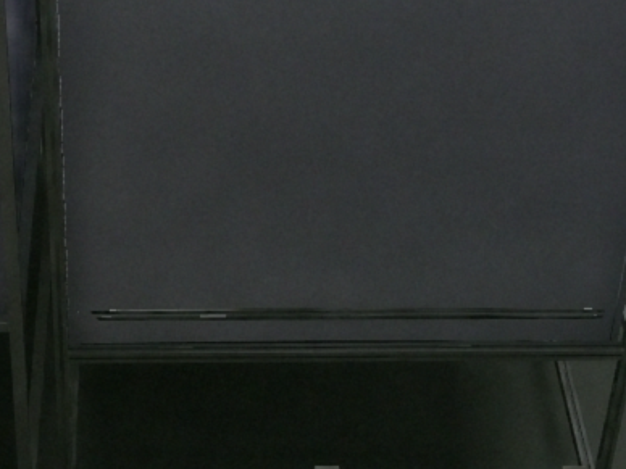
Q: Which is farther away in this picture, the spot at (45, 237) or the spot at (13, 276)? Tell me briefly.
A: Looks like the spot at (45, 237).
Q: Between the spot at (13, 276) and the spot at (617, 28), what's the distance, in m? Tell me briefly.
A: That's roughly 1.35 m.
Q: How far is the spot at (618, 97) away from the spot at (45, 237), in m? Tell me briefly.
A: It's about 1.95 m.
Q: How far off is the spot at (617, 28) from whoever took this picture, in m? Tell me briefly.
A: Roughly 3.84 m.
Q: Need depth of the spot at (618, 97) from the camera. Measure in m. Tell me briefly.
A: The camera is 3.96 m from the spot at (618, 97).
